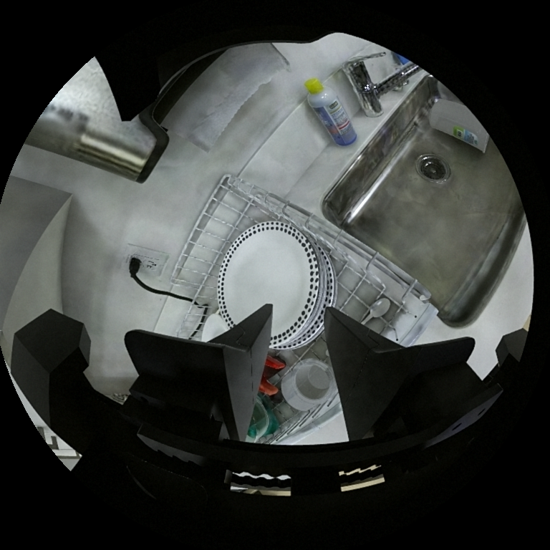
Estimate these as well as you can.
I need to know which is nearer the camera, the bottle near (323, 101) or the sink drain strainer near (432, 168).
bottle
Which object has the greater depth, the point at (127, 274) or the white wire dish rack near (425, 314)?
point at (127, 274)
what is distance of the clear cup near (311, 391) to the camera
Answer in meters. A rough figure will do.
0.34
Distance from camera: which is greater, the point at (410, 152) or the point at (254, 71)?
point at (410, 152)
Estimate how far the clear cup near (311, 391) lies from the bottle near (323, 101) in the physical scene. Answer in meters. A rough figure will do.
0.60
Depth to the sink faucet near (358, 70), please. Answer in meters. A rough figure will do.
0.24
